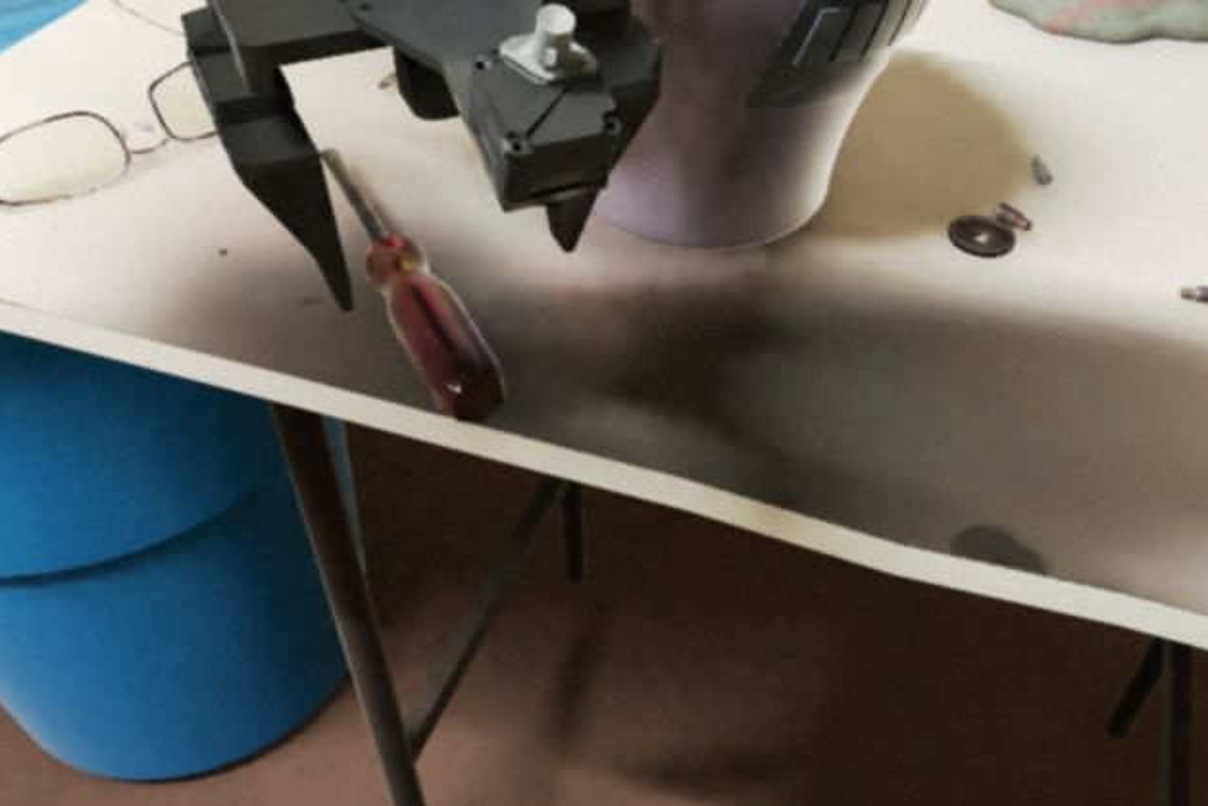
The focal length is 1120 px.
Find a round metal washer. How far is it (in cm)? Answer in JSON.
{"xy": [993, 229], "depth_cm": 51.3}
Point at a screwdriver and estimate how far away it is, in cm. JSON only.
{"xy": [460, 360], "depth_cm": 38.7}
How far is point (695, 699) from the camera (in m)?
1.286
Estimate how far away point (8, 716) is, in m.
1.215
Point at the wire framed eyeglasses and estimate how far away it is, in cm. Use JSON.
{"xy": [39, 160], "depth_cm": 48.0}
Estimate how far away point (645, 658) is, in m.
1.321
